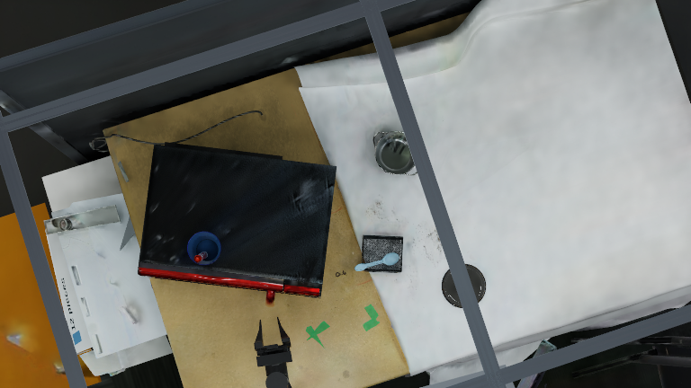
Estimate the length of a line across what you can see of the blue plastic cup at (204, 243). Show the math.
Physical span ≈ 8.8 cm
Edge pixels: (204, 231), (204, 264)
Span in the image = 264 - 231 = 33 px
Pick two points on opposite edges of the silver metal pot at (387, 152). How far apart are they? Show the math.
Physical span ≈ 12.8 cm
Edge pixels: (385, 132), (399, 174)
Span in the image = √((399 - 385)² + (174 - 132)²) = 44 px
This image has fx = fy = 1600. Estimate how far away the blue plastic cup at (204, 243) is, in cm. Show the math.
Distance = focal length · physical span / span in the image = 1600 · 8.8 / 33 = 426.7 cm
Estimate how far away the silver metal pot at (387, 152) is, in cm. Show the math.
Distance = focal length · physical span / span in the image = 1600 · 12.8 / 44 = 465.5 cm
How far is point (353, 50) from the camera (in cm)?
450.8
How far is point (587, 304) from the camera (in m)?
4.46
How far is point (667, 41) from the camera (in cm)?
453.5
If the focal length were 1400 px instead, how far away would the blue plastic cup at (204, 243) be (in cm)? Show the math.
Distance = focal length · physical span / span in the image = 1400 · 8.8 / 33 = 373.3 cm
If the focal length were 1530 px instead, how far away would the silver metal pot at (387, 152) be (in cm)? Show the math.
Distance = focal length · physical span / span in the image = 1530 · 12.8 / 44 = 445.1 cm
